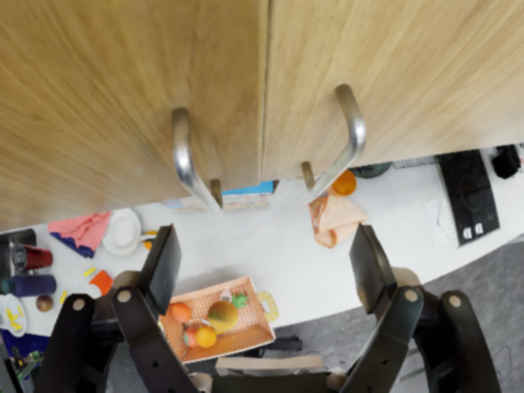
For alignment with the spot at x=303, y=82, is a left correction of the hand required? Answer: no
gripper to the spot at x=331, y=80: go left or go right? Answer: right
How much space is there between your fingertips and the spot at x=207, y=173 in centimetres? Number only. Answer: 7.5
